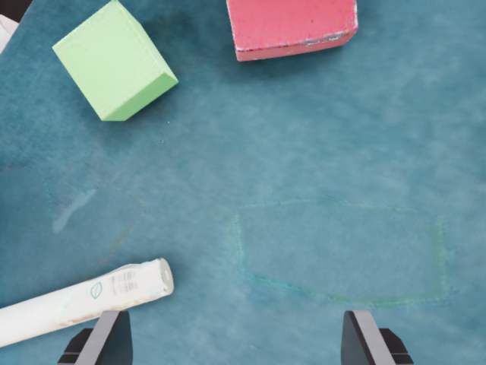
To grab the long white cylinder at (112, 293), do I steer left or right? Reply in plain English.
Left for the long white cylinder.
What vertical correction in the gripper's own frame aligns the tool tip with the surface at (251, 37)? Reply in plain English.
The gripper's vertical error to the surface at (251, 37), expressed in its own frame, is 9.3 cm up.
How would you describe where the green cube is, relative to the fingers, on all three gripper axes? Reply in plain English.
11.9 cm to the left, 7.3 cm up and 25.5 cm forward.
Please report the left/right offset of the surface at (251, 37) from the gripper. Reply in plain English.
About 1.0 cm to the right.
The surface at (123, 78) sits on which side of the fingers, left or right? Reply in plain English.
It's left for the surface at (123, 78).
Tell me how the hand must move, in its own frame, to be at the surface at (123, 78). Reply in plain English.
Using the gripper's own axes, the move from the fingertips to the surface at (123, 78) is 9.9 cm to the left, 6.0 cm up and 25.2 cm forward.
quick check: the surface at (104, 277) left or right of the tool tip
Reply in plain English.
I'm going with left.
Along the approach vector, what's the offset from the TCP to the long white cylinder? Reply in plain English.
24.1 cm more.
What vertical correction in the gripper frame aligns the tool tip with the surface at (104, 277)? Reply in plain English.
The up/down move of the end effector in its own frame that lines it up with the surface at (104, 277) is 13.3 cm down.
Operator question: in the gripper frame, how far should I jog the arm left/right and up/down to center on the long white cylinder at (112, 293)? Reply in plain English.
It's 12.4 cm to the left and 14.2 cm down in the gripper's frame.
